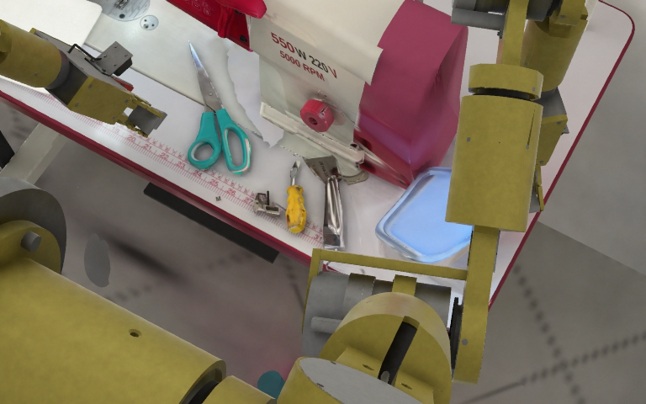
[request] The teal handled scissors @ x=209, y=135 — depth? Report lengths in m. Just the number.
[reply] 1.3
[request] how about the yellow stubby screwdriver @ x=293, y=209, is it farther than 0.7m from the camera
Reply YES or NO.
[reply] YES.
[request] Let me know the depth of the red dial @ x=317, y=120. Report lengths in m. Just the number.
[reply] 1.2
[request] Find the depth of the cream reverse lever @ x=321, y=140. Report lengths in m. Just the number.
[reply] 1.2
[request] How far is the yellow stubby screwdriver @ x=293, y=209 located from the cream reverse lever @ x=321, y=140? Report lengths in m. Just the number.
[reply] 0.1
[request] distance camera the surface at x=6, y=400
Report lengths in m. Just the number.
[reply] 0.5
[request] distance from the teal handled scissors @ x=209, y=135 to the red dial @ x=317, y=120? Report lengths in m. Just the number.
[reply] 0.2
